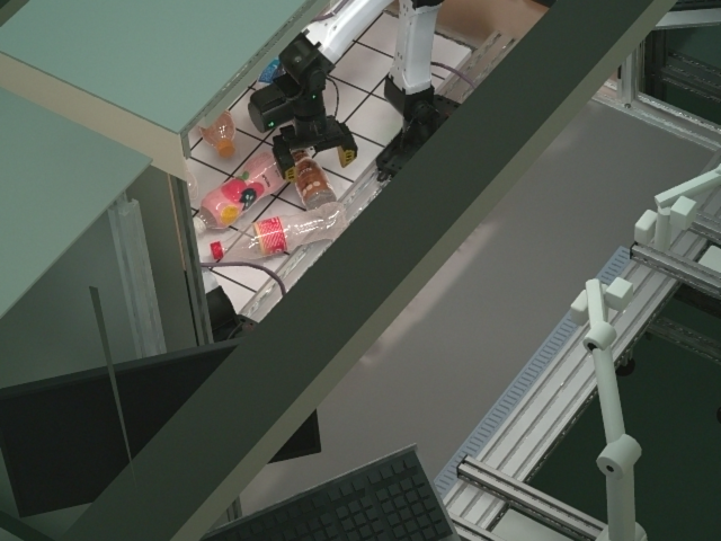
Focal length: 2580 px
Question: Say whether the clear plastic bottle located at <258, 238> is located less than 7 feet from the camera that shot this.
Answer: No.

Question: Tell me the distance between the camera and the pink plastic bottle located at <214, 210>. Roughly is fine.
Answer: 15 feet.

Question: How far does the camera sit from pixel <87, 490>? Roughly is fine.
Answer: 12 feet.

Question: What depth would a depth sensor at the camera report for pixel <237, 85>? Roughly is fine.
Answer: 11 feet.

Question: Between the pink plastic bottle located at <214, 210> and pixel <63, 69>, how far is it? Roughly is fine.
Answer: 4 feet.

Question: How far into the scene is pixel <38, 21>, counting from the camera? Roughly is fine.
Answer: 11 feet.

